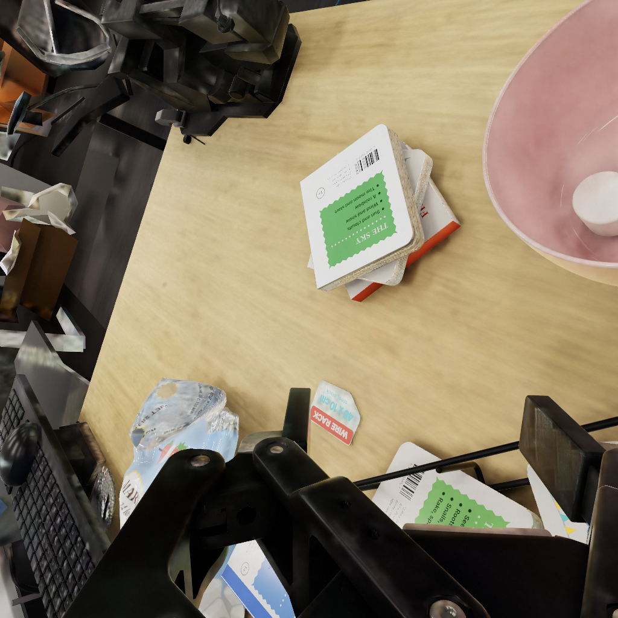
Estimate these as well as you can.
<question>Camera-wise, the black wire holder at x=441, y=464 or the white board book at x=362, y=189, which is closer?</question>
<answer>the black wire holder</answer>
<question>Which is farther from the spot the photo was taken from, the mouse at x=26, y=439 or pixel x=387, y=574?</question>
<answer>the mouse at x=26, y=439</answer>
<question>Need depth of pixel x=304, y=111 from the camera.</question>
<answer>around 45.5 cm</answer>
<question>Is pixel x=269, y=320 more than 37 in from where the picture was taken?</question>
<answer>no</answer>
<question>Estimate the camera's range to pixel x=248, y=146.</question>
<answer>around 51.2 cm</answer>
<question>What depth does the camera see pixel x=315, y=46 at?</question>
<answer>around 45.9 cm</answer>
